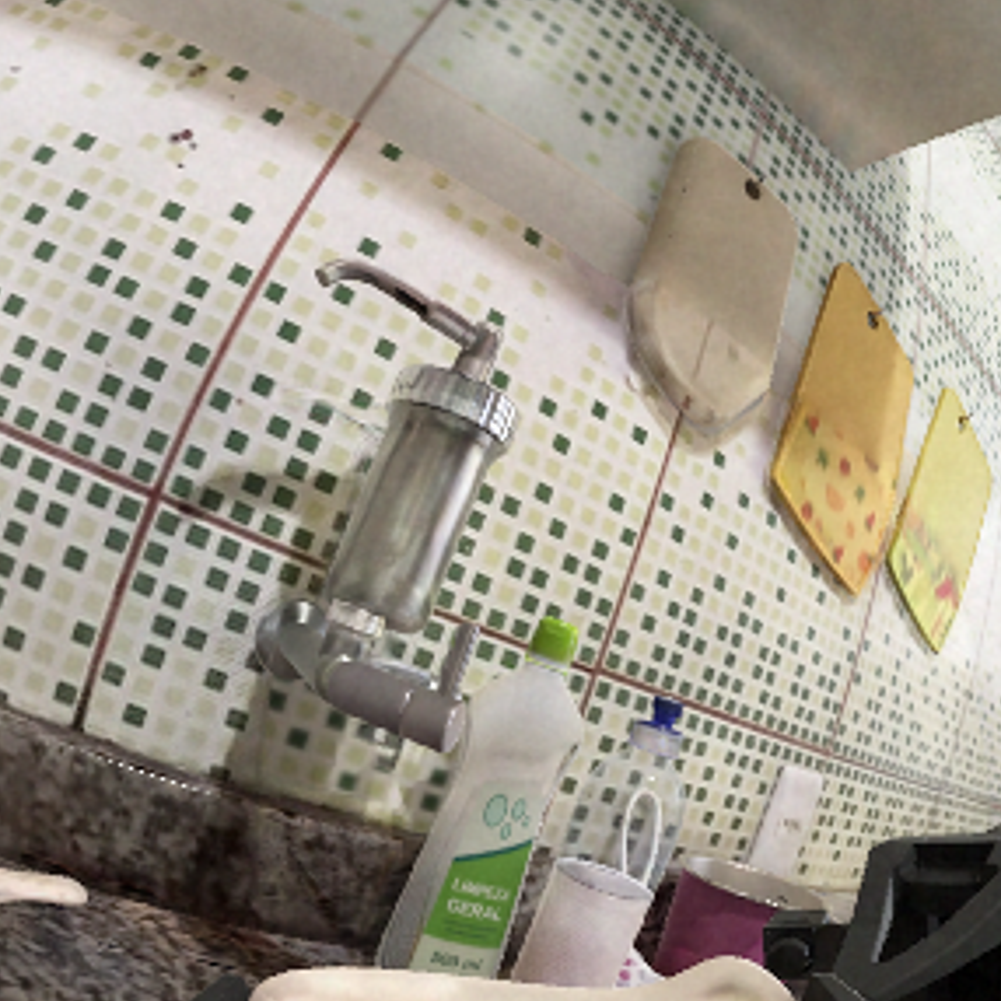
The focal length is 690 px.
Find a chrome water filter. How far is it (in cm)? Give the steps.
Pixel: (407, 512)
Edge pixels: (367, 474), (467, 521)
Span in pixels = √((467 − 367)² + (521 − 474)²) = 110 px
Actual span ≈ 5.5 cm
Depth = focal length × actual span / span in pixels = 690 × 5.5 / 110 = 34.5 cm
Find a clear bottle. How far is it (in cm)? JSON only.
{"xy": [582, 894], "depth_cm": 31.7}
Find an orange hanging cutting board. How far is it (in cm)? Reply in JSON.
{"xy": [827, 467], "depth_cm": 59.1}
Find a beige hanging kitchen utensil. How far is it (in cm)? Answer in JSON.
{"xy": [729, 257], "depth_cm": 51.3}
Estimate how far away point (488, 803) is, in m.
0.356
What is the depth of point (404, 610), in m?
0.319
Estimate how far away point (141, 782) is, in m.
0.319
